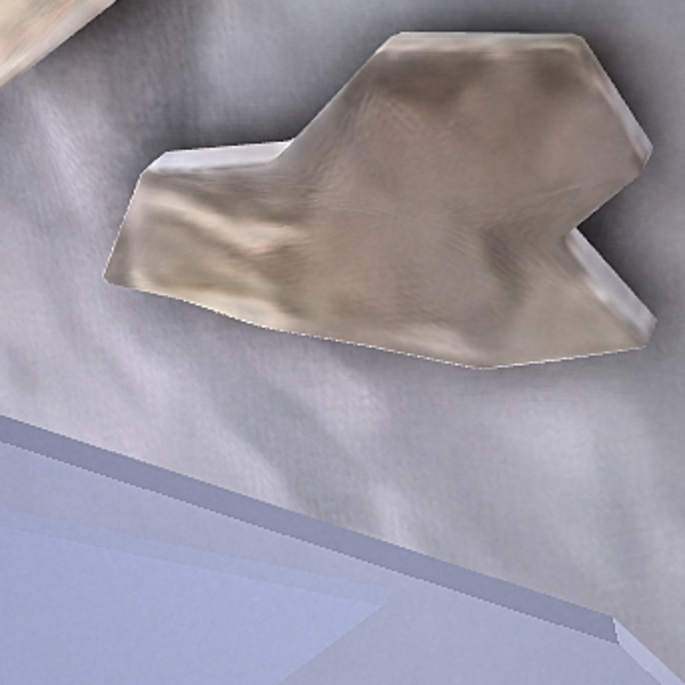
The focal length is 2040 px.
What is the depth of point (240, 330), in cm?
23.3
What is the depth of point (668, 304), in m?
0.21
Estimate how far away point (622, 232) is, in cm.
21.0
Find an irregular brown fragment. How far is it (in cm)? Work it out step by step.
Location: (434, 140)
Edges: (130, 200), (606, 200)
Size in the image = 606 − 130 = 476 px
Physical size ≈ 5.1 cm
Depth = focal length × physical size ÷ size in the image = 2040 × 5.1 ÷ 476 = 21.9 cm
